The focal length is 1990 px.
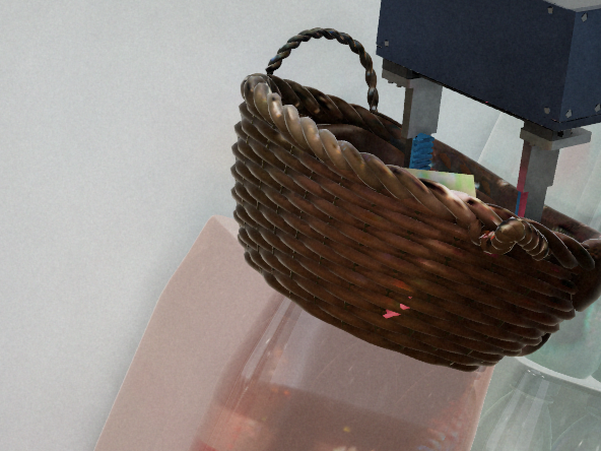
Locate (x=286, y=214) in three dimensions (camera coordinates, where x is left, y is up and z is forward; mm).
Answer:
(9, 7, 1248)

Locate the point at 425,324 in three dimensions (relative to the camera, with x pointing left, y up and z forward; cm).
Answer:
(-7.6, -6.0, 120.0)

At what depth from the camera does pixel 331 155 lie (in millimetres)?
1207

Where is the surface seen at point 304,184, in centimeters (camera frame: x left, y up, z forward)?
(-0.2, 2.5, 122.9)

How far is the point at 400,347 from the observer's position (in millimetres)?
1216

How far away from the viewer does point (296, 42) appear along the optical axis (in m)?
1.398

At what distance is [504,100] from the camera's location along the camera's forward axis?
1200 mm

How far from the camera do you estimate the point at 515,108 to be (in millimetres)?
1194

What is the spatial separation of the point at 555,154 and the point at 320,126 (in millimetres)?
241

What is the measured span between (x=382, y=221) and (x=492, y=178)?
0.231m

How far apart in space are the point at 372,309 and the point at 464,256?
0.069m

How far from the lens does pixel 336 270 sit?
1.207m

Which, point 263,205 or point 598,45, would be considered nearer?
point 598,45

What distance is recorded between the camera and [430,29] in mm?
1237

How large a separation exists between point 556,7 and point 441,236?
0.489 ft

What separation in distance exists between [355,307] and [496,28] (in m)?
0.188

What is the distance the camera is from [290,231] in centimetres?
124.6

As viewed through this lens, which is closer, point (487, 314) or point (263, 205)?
point (487, 314)

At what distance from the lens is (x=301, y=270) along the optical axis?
1.233 m

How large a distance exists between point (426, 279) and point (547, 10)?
0.173 meters
